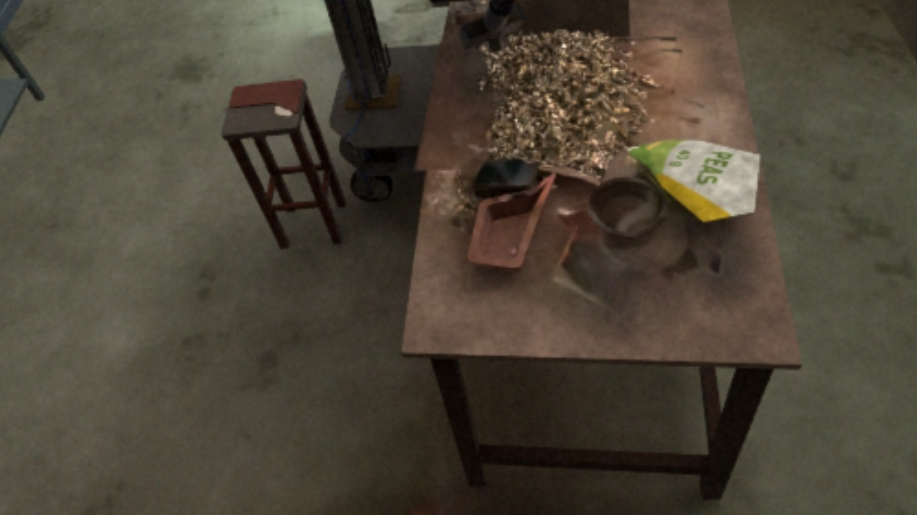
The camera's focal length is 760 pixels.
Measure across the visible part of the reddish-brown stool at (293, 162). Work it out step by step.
Physical span ~ 32.3 cm
Opposite edges: (246, 179), (328, 151)
Span in the image = sqrt((328 - 246)**2 + (179 - 151)**2) = 87 px
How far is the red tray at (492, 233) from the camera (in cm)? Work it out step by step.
Physical span ~ 14.2 cm
Opposite edges: (478, 205), (537, 227)
Span in the image = sqrt((537 - 478)**2 + (227 - 205)**2) = 63 px
Depth = focal length * physical span / span in the image = 760 * 14.2 / 63 = 171.3 cm
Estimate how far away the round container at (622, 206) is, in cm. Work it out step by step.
Physical span ~ 16.5 cm
Opposite edges: (589, 208), (667, 208)
Span in the image = 667 - 589 = 78 px
Depth = focal length * physical span / span in the image = 760 * 16.5 / 78 = 160.8 cm
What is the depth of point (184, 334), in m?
2.689
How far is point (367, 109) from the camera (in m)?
2.722
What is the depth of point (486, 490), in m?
2.181
